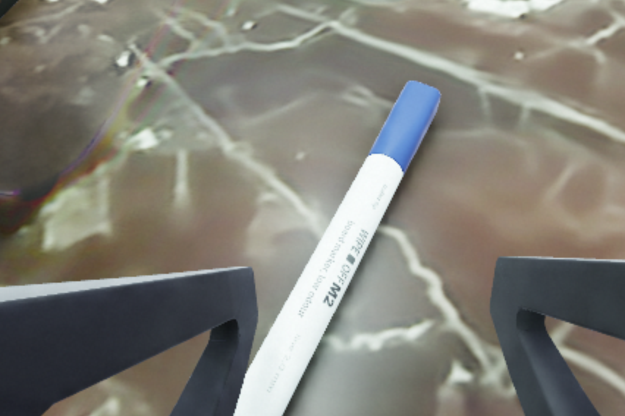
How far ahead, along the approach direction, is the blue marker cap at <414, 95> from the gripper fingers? Moving straight along its axis, the tool tip reaches the level of the blue marker cap at <414, 95> after 85 mm.
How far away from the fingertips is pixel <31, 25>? Measured from the fingertips, pixel <31, 25> is 223 mm away.
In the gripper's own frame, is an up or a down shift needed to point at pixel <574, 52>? For pointing at pixel <574, 52>, the required vertical shift in gripper coordinates is up.
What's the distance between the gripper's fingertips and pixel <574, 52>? From the end effector fingertips to pixel <574, 52> it is 177 mm.
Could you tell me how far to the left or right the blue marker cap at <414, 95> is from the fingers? The left-right offset of the blue marker cap at <414, 95> with respect to the end effector is 19 mm right.
